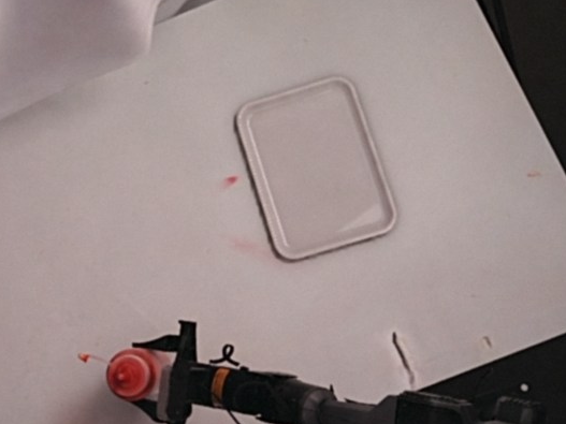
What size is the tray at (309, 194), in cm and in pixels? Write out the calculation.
Actual size: about 25.9 cm
Edge pixels: (292, 89), (340, 245)
Size in pixels = sqrt((340 - 292)^2 + (245 - 89)^2) = 163 px
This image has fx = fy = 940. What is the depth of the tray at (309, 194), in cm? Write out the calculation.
Distance from the camera = focal length * actual size / size in pixels = 940 * 25.9 / 163 = 149.4 cm
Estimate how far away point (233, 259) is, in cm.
148.0
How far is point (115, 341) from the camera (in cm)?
148.3
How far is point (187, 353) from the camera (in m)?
1.316
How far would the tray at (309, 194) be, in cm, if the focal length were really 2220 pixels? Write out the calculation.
Distance from the camera = focal length * actual size / size in pixels = 2220 * 25.9 / 163 = 352.7 cm
